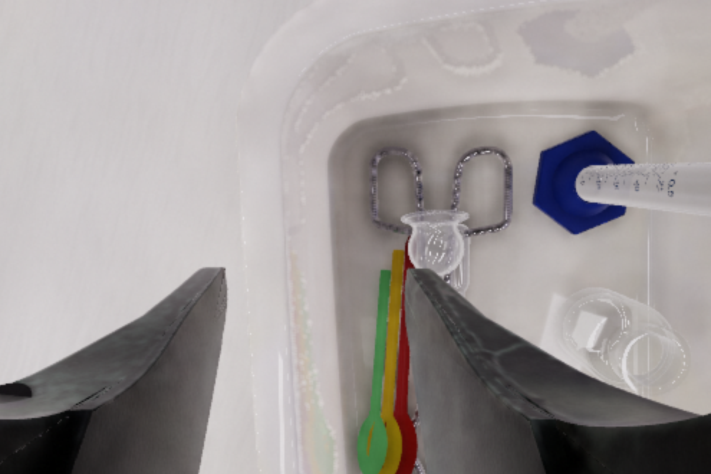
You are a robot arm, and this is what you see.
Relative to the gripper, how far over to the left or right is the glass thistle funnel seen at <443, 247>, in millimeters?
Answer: Estimate: 63 mm right.
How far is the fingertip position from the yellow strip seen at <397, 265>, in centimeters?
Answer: I'd put it at 22.8 cm.
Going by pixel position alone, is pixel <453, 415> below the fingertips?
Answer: Yes.
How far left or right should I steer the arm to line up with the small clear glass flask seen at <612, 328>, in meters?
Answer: Around 0.145 m right.
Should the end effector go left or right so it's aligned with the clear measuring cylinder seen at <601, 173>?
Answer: Looks like right.
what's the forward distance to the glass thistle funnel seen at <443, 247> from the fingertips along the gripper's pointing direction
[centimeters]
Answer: It's 11.0 cm.
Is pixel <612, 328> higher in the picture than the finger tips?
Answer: No.
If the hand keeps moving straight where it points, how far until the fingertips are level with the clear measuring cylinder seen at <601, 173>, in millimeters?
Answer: Approx. 134 mm.
